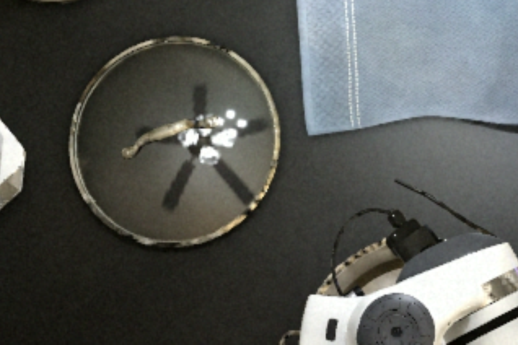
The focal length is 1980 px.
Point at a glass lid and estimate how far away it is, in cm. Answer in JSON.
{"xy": [139, 153], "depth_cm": 232.6}
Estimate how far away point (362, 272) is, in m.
2.267
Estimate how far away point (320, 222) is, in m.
2.309
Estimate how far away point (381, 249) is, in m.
2.197
